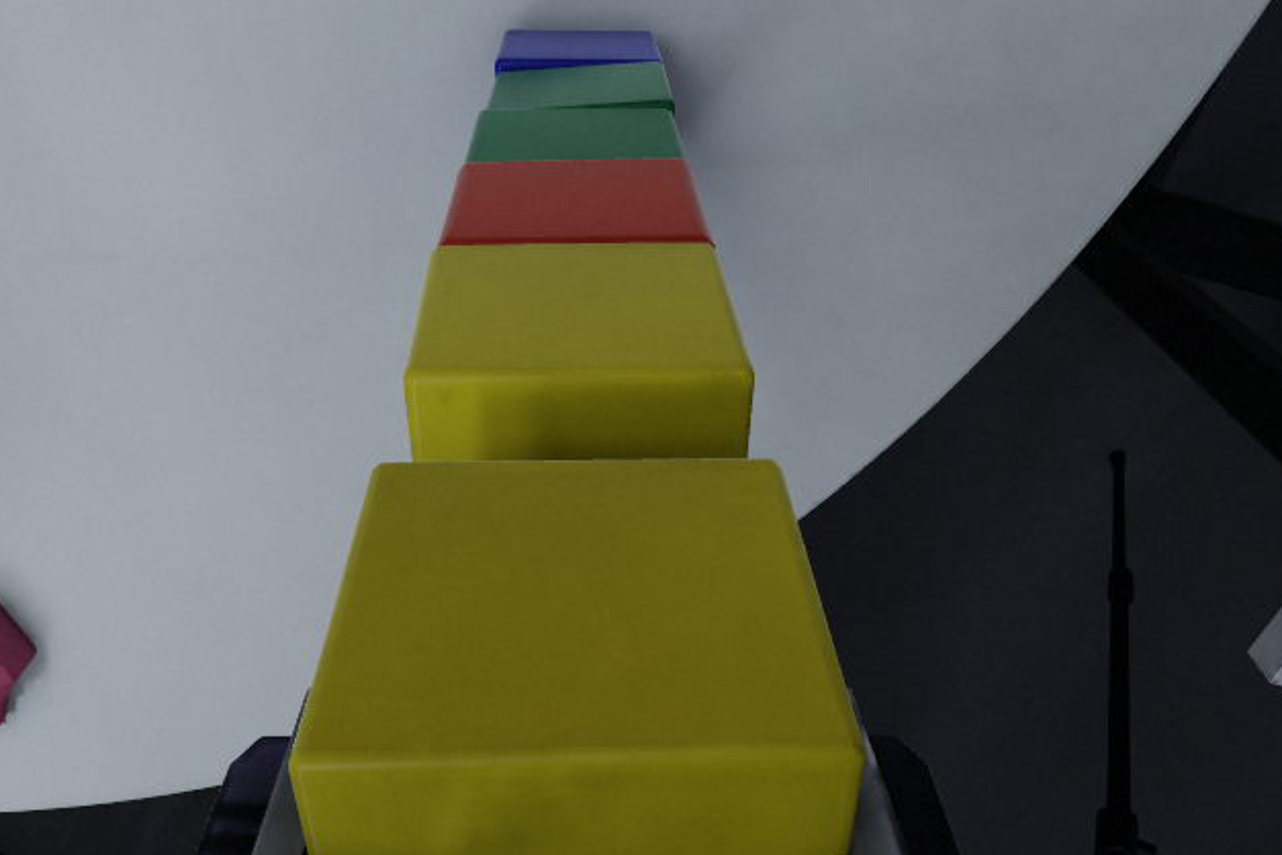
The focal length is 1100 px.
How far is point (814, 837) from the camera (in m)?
0.098
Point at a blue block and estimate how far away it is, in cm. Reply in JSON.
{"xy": [522, 50], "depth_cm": 33.0}
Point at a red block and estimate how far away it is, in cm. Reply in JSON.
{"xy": [485, 205], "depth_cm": 21.0}
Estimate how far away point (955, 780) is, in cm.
161.1
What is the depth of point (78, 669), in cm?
50.9
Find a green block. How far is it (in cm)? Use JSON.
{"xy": [530, 86], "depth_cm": 30.0}
